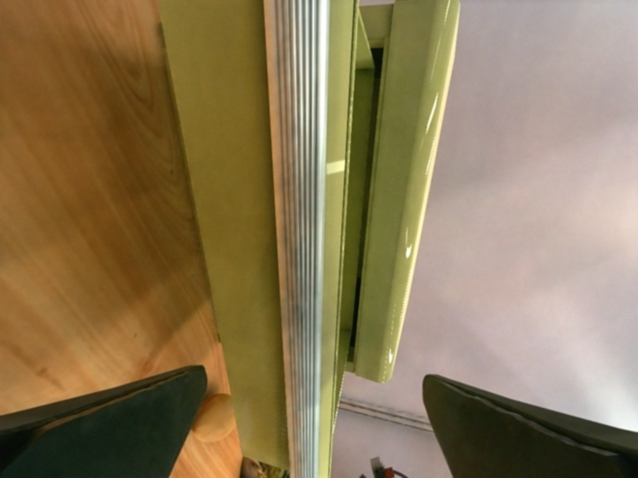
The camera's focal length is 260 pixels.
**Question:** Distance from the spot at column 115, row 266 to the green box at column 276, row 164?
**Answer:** 15.0 centimetres

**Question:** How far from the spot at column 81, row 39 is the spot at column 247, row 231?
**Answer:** 13.5 centimetres

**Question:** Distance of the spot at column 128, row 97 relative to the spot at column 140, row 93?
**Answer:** 1.0 centimetres

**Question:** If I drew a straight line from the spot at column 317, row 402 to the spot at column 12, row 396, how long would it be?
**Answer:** 14.0 centimetres

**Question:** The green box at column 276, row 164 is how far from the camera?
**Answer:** 7.0 centimetres

